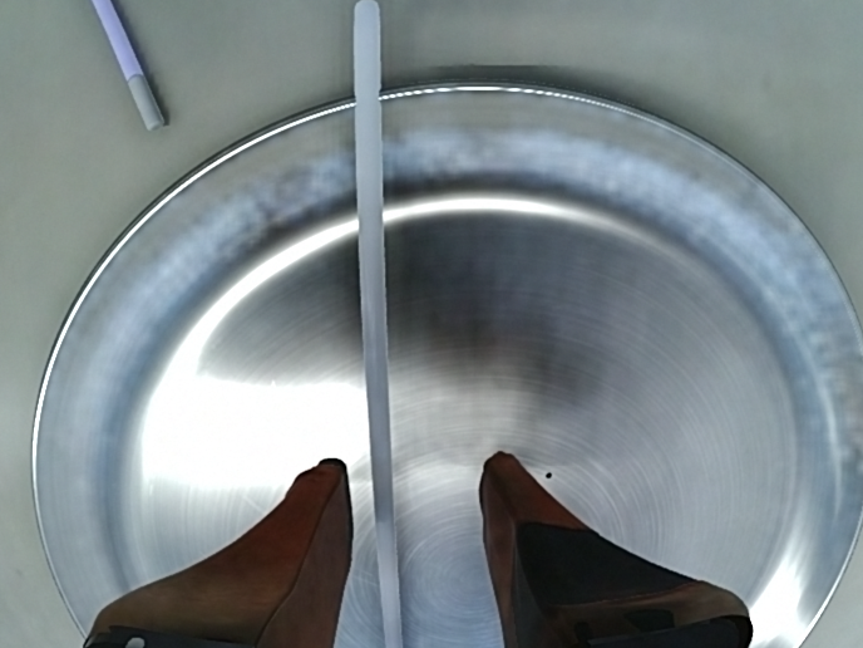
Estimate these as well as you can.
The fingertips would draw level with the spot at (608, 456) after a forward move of 14 mm.
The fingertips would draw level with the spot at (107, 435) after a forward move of 11 mm.
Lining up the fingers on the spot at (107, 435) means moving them 86 mm to the left and 5 mm up.
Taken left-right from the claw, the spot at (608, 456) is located 52 mm to the right.
